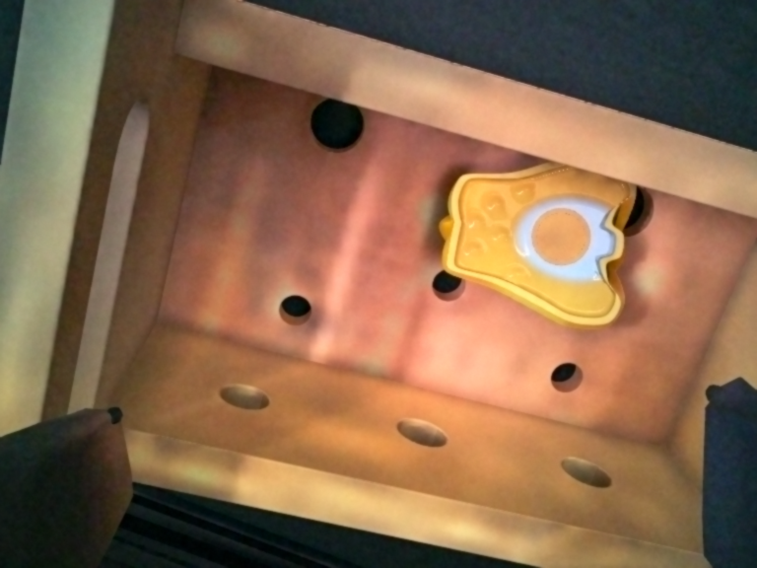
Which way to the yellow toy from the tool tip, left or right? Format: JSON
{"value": "right"}
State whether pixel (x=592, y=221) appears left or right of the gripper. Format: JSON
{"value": "right"}
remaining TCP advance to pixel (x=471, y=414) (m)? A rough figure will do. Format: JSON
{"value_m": 0.15}
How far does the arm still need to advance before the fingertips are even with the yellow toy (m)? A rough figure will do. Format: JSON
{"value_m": 0.15}
